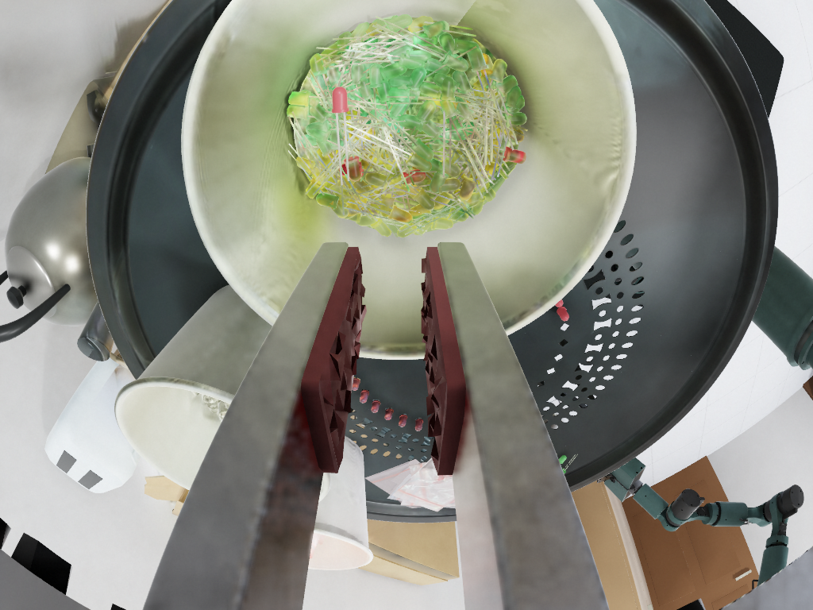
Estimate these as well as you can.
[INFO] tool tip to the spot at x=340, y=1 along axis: 1.6 in
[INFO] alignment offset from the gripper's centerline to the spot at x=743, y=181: Right by 8.2 in, up by 0.9 in
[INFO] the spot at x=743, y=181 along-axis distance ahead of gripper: 3.9 in
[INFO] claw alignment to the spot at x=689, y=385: Right by 9.7 in, down by 5.9 in
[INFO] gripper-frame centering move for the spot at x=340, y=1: Left by 0.6 in, up by 2.7 in
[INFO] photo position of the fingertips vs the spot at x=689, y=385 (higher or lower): Higher
